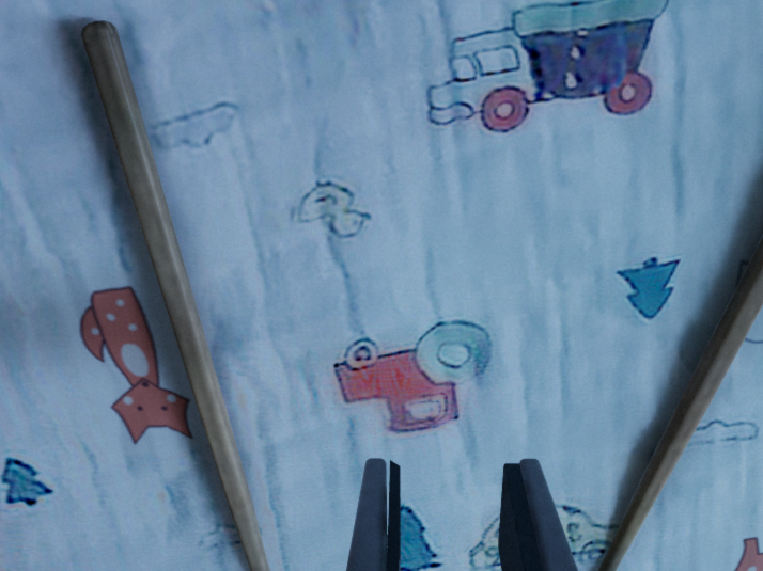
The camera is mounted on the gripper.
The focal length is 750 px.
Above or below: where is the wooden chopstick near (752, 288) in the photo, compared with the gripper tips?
above

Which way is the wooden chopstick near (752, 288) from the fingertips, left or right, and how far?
right by 3.2 in

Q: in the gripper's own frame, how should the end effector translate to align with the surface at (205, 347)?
left by 2.5 in, up by 0.0 in

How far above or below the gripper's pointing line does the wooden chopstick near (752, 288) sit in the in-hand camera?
up by 0.8 in

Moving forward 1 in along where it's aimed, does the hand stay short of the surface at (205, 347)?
yes

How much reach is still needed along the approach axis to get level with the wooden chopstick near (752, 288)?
2.4 in

